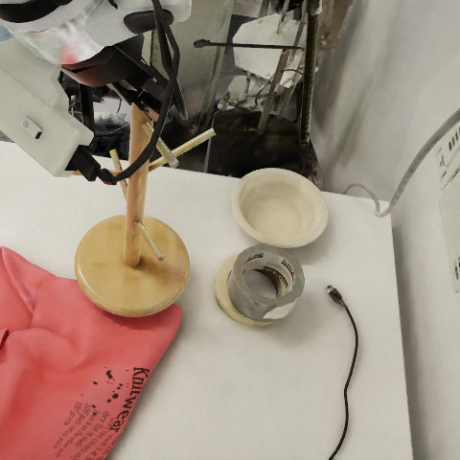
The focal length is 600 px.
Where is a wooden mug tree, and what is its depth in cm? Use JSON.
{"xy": [129, 283], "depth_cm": 83.7}
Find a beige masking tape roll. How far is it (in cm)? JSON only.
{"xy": [226, 308], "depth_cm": 87.8}
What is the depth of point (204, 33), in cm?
162.7
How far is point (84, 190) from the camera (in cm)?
100.9
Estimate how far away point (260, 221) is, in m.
0.993
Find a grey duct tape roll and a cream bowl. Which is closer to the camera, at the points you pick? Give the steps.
Grey duct tape roll: at (261, 312), depth: about 84.1 cm
Cream bowl: at (293, 222), depth: about 99.6 cm
Compare the depths: 84.1 < 99.6
Closer: grey duct tape roll
